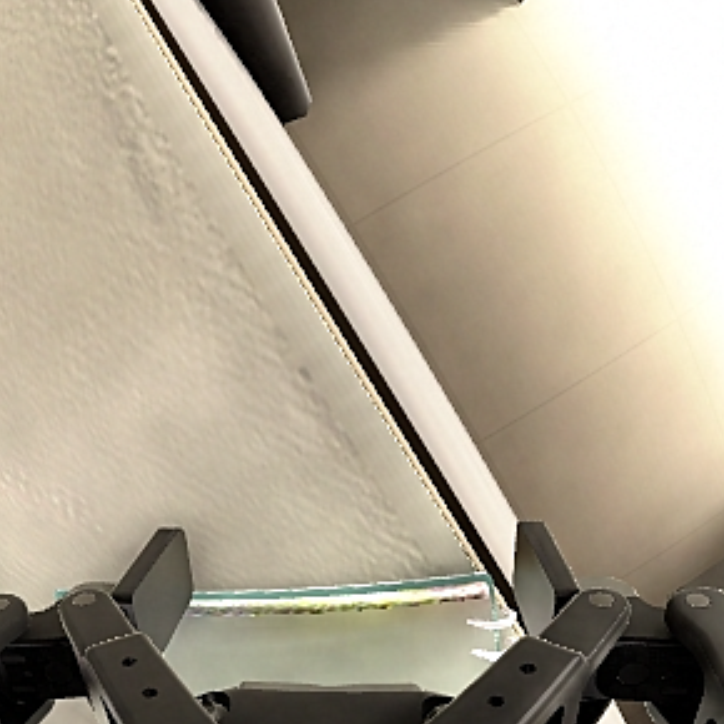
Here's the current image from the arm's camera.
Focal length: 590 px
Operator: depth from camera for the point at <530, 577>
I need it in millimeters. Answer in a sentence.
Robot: The camera sees the point at <530, 577> at a depth of 128 millimeters.
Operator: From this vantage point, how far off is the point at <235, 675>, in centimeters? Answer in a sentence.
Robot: Along the camera's viewing axis, the point at <235, 675> is 14.8 centimeters out.
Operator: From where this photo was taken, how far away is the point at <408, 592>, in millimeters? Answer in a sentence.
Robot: The z-distance from the camera to the point at <408, 592> is 148 millimeters.
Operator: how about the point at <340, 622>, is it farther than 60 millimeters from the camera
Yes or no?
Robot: yes
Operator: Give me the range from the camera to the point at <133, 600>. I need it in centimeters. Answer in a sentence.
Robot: The distance from the camera to the point at <133, 600> is 11.2 centimeters.
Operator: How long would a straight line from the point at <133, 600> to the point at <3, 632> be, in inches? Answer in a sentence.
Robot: The Euclidean distance from the point at <133, 600> to the point at <3, 632> measures 1.1 inches.
